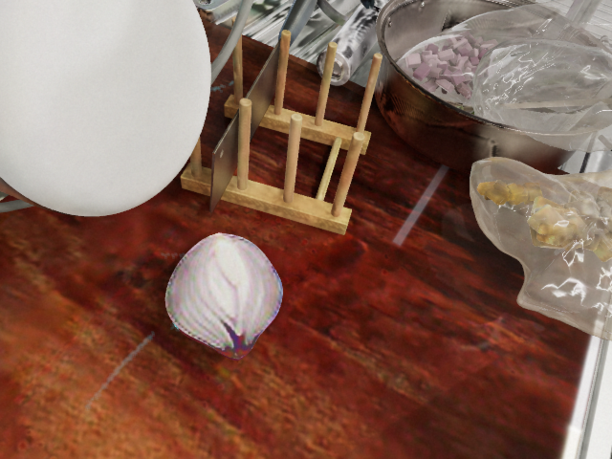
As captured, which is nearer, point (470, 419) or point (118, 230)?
point (470, 419)

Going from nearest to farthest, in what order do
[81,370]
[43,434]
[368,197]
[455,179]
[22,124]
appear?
[22,124] → [43,434] → [81,370] → [368,197] → [455,179]

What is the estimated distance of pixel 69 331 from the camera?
1.122 ft

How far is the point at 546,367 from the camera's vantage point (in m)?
0.37

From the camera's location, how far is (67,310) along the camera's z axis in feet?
1.15

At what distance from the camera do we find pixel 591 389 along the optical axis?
14.23 inches

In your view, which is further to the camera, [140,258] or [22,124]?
[140,258]

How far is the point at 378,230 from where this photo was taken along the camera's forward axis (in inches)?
17.03

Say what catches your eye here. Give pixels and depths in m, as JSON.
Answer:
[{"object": "purple onion", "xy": [202, 295], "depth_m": 0.328}, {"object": "wooden rack", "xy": [320, 216], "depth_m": 0.413}, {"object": "plastic bag", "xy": [590, 272], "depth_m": 0.348}]

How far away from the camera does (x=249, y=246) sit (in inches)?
14.07

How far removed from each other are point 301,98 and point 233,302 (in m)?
0.30

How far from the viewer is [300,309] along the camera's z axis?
37.4 cm

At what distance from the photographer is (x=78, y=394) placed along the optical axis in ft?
1.04

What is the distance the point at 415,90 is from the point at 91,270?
33.4 centimetres

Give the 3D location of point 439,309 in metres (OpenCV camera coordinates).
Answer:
(0.111, 0.067, 0.389)

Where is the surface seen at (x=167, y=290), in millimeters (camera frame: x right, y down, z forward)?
(-96, 42, 327)

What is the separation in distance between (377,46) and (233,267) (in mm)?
421

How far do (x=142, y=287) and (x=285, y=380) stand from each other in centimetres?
13.3
